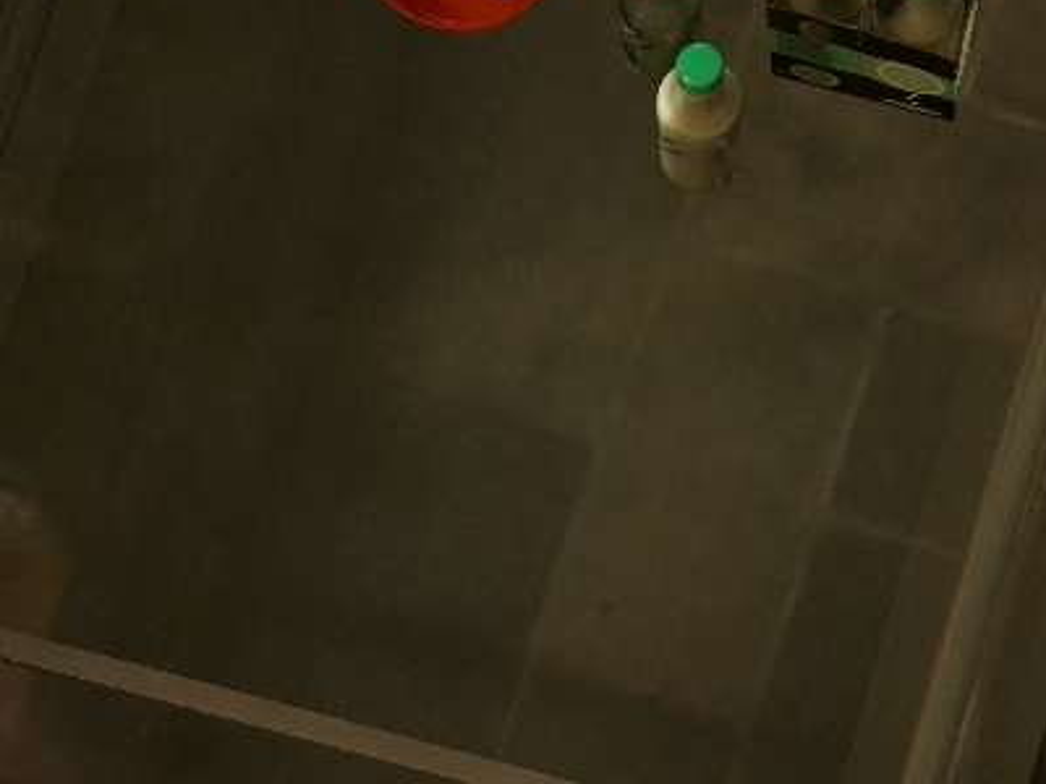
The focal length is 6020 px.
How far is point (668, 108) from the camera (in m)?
3.239
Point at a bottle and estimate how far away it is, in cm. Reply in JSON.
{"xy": [678, 24], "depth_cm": 325.8}
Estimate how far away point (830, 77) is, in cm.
333.5
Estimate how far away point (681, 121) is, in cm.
323.6
